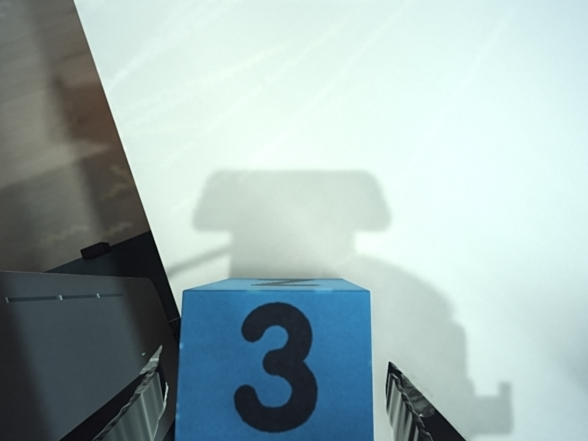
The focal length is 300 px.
camera depth of the spot at x=22, y=317: 37.9 cm.
the spot at x=309, y=242 depth: 13.1 cm.
the spot at x=287, y=338 vs the spot at x=126, y=111 farther: The spot at x=126, y=111.
